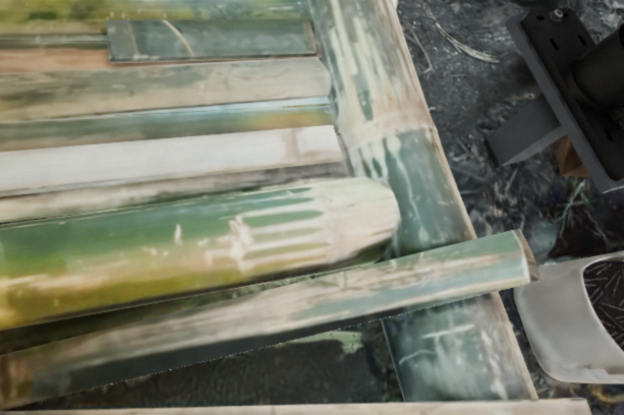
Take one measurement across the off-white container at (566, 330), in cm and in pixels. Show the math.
Actual size ≈ 12.4 cm
Edge pixels: (588, 257), (588, 383)
Size in pixels = 383 - 257 = 126 px
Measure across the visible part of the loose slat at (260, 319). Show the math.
Actual size ≈ 4.7 cm
Edge pixels: (254, 293), (267, 346)
Size in pixels = √((267 - 254)² + (346 - 293)²) = 55 px
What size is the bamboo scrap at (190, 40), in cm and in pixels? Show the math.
Actual size ≈ 21.5 cm
Edge pixels: (107, 41), (314, 39)
Size in pixels = √((314 - 107)² + (41 - 39)²) = 207 px
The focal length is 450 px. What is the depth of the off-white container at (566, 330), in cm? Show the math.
Depth = focal length × actual size / size in pixels = 450 × 12.4 / 126 = 44.3 cm
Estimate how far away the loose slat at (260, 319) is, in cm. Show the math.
Depth = focal length × actual size / size in pixels = 450 × 4.7 / 55 = 38.5 cm
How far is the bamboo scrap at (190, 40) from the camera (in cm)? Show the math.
Depth = focal length × actual size / size in pixels = 450 × 21.5 / 207 = 46.7 cm
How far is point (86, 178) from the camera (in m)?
0.387
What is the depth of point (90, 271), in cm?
35.6
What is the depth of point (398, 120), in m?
0.444
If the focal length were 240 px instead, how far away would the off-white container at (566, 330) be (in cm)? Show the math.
Depth = focal length × actual size / size in pixels = 240 × 12.4 / 126 = 23.6 cm
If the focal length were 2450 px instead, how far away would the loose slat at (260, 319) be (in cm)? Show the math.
Depth = focal length × actual size / size in pixels = 2450 × 4.7 / 55 = 209.4 cm
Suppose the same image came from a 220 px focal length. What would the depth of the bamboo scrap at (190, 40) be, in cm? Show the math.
Depth = focal length × actual size / size in pixels = 220 × 21.5 / 207 = 22.9 cm
